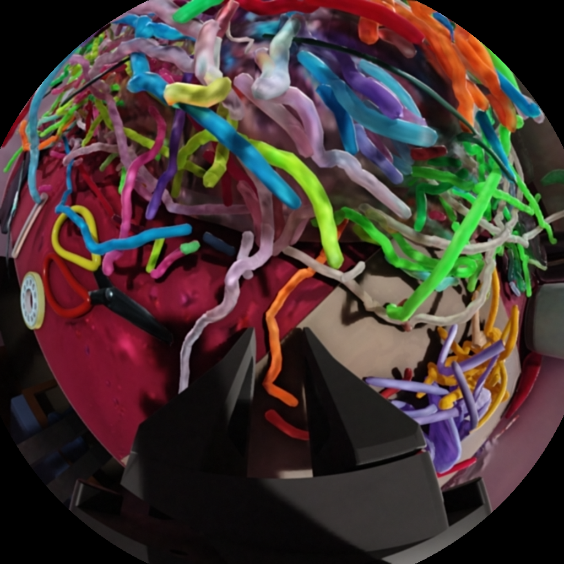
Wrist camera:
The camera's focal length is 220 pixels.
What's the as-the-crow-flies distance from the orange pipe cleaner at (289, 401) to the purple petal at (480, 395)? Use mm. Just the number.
123
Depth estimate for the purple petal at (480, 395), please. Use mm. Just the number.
81
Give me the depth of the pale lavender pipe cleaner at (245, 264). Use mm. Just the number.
74
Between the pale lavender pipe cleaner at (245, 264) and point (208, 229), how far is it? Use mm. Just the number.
62
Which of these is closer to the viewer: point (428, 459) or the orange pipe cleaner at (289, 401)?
point (428, 459)
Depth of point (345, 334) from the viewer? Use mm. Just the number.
116
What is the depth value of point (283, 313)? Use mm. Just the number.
120
